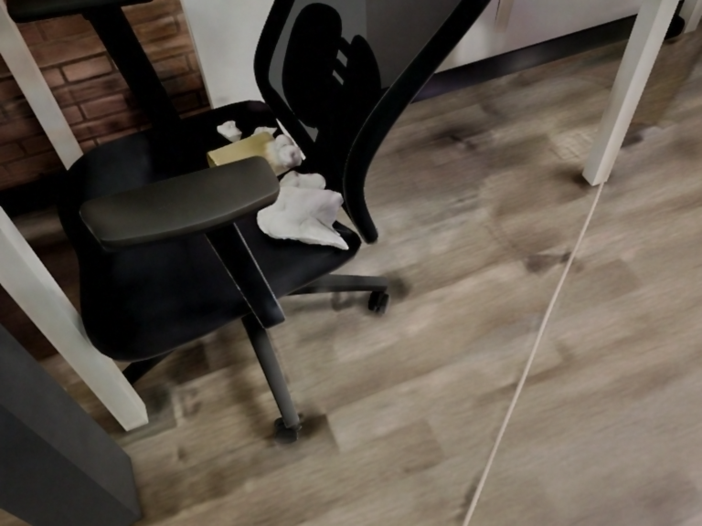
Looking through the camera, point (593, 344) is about 1.5 metres away.
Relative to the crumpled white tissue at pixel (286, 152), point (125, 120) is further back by 0.5 metres.
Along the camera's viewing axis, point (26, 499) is 1.0 metres out.
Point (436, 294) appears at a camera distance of 1.6 metres.
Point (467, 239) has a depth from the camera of 1.7 metres.
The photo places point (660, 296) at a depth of 1.5 metres.
